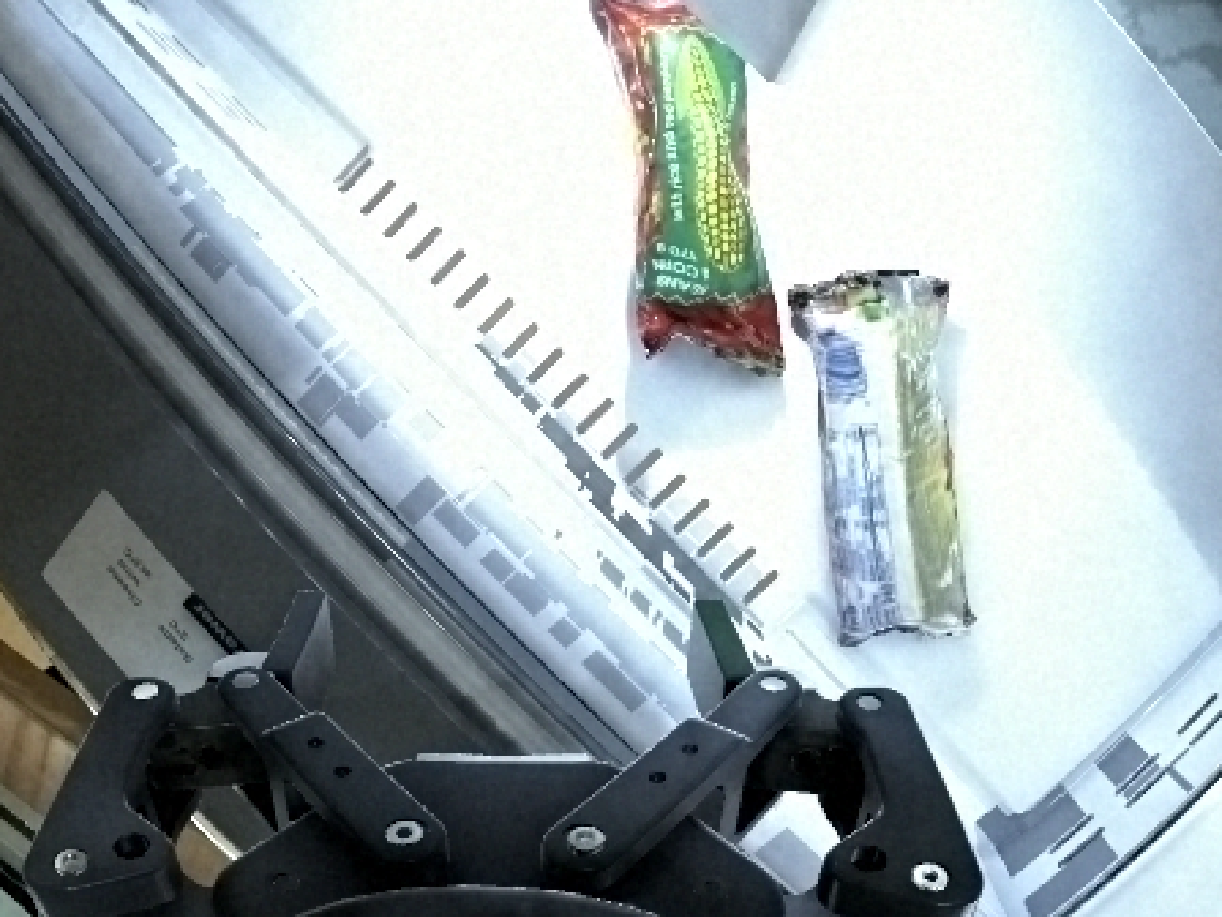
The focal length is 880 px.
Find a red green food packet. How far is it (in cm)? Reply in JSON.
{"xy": [699, 146], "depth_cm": 33.1}
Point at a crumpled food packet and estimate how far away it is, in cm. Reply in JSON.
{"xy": [912, 476], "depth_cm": 33.7}
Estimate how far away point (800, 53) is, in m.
0.177
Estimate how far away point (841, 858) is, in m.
0.111
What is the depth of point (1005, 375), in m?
0.364
